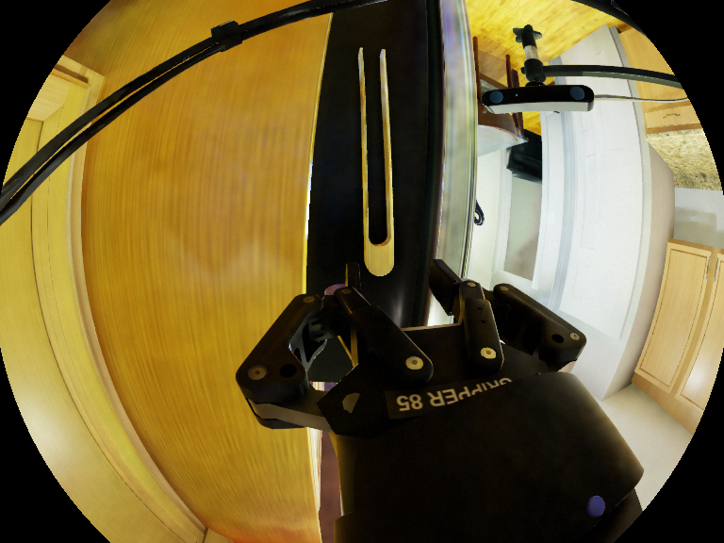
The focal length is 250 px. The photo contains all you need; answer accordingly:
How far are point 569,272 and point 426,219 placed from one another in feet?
5.78

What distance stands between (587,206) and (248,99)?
186.5 cm

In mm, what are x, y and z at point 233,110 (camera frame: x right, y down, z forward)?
(-117, -147, 180)

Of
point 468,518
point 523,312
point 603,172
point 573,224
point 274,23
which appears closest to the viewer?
point 468,518

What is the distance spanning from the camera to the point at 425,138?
0.728 feet

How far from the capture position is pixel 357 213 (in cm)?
23.0

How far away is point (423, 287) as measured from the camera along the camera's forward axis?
257 mm

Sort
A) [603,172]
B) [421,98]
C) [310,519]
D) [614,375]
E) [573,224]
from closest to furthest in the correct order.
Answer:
[421,98] → [310,519] → [614,375] → [603,172] → [573,224]

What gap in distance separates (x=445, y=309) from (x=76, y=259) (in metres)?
0.40

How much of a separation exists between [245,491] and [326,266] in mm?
407

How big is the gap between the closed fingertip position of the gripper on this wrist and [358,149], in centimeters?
12.5

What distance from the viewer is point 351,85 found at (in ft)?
0.66

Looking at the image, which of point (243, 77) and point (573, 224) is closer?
point (243, 77)

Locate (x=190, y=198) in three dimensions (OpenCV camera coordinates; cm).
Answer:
(-15.8, -6.8, 19.2)

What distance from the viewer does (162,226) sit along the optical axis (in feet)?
0.64

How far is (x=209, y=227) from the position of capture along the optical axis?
200mm

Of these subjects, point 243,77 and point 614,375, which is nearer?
point 243,77

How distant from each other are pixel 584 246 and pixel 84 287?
2.07 m

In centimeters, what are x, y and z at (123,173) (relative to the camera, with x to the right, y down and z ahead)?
(-25.9, -10.6, 17.5)

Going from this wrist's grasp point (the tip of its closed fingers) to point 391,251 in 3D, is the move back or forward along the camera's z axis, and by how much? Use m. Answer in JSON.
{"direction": "forward", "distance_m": 0.051}

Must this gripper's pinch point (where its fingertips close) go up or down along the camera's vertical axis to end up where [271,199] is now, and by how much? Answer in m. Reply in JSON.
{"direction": "up", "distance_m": 0.062}

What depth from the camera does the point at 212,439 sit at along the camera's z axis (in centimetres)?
25.0

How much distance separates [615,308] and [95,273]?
190.1 cm

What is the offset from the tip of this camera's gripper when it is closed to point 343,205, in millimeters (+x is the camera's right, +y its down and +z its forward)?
(-38, -61, 57)

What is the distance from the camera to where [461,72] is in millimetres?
208

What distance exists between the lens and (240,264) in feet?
0.69

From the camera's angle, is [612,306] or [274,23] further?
[612,306]
